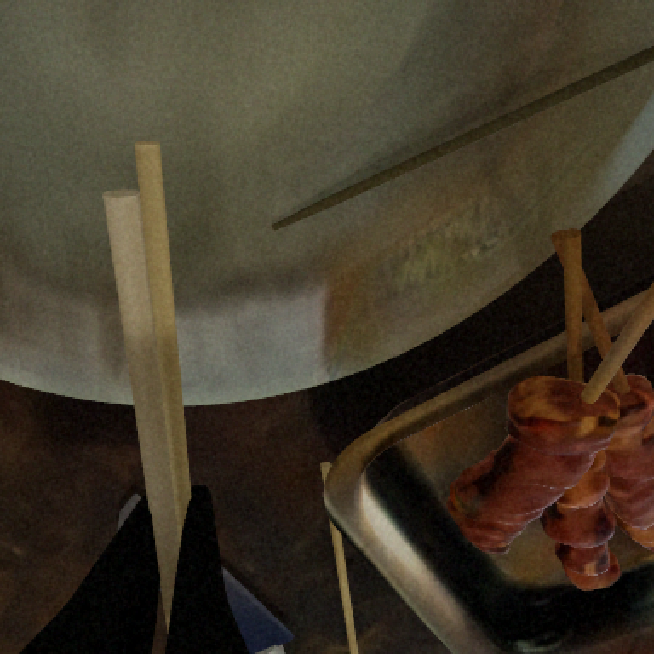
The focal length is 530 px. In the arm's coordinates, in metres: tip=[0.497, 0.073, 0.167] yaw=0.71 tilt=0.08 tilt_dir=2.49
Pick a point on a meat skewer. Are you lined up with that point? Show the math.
Meat skewer: at (511, 479)
Where the gripper would land: (213, 311)
Error right in the image ~ 0.111 m
Error up in the image ~ -0.056 m
Image right, in the arm's axes = (cos(yaw), sin(yaw)) = (cos(0.71), sin(0.71)) = (0.758, 0.652)
Image up, in the arm's axes = (-sin(yaw), cos(yaw)) = (-0.652, 0.758)
Move = error right * image right + error up * image up = 0.111 * (0.758, 0.652) + (-0.056) * (-0.652, 0.758) = (0.121, 0.030) m
New position = tip + move = (0.497, 0.073) + (0.121, 0.030) = (0.618, 0.103) m
Length of the move = sqrt(0.121**2 + 0.030**2) = 0.125 m
Lined up (within 0.02 m)? 0.125 >= 0.02, so no
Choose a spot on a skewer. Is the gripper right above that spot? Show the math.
Skewer: at (341, 571)
Where the gripper would land: (213, 311)
Error right in the image ~ 0.061 m
Error up in the image ~ -0.163 m
Image right, in the arm's axes = (cos(yaw), sin(yaw)) = (cos(0.71), sin(0.71)) = (0.758, 0.652)
Image up, in the arm's axes = (-sin(yaw), cos(yaw)) = (-0.652, 0.758)
Move = error right * image right + error up * image up = 0.061 * (0.758, 0.652) + (-0.163) * (-0.652, 0.758) = (0.153, -0.084) m
New position = tip + move = (0.497, 0.073) + (0.153, -0.084) = (0.650, -0.011) m
Length of the move = sqrt(0.153**2 + (-0.084)**2) = 0.175 m
Lined up (within 0.02 m)? 0.175 >= 0.02, so no
